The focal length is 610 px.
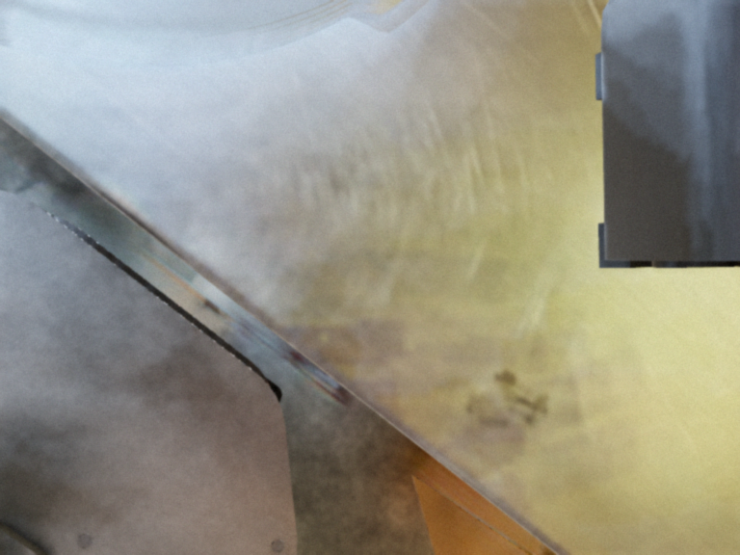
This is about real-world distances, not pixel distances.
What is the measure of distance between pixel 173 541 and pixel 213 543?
0.120 ft

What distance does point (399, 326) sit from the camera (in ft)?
0.61

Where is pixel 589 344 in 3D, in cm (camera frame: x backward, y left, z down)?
(-20.2, -7.3, 2.2)

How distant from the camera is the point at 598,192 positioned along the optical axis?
20.5cm

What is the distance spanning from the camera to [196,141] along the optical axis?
0.18m

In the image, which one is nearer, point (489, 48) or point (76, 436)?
point (489, 48)

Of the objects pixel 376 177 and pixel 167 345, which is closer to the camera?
pixel 376 177

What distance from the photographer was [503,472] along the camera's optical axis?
19.3 centimetres

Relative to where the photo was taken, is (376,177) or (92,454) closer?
(376,177)

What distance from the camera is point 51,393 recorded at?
55.4 cm

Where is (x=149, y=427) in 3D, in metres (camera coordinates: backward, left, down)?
(-0.572, 0.208, 0.141)

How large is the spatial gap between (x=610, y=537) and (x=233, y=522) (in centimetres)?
46.5

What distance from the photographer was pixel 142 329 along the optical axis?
1.886 ft

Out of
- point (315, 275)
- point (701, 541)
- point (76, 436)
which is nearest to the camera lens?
point (315, 275)

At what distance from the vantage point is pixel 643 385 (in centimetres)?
20.6

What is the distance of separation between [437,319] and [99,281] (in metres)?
0.47

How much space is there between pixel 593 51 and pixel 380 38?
2.95 inches

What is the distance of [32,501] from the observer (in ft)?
1.79

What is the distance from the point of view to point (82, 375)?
56.1 cm

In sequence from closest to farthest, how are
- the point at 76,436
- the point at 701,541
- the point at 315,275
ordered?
the point at 315,275 → the point at 701,541 → the point at 76,436

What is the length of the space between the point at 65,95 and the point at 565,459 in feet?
0.61

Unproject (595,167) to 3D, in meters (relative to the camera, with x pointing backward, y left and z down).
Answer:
(-0.206, -0.076, -0.037)

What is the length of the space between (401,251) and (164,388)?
1.489 ft
